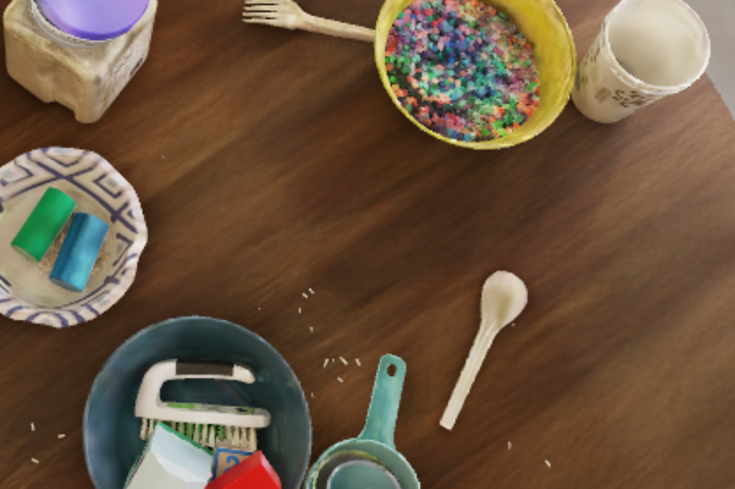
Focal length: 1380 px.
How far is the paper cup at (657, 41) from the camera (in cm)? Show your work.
Actual size: about 9.1 cm
Endpoints: (603, 41), (708, 41)
Apparent size = 708 - 603 = 105 px
Distance from the camera = focal length * actual size / apparent size = 1380 * 9.1 / 105 = 119.6 cm
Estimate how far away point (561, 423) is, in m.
1.149
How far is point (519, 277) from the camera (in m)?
1.191
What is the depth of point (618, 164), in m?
1.235
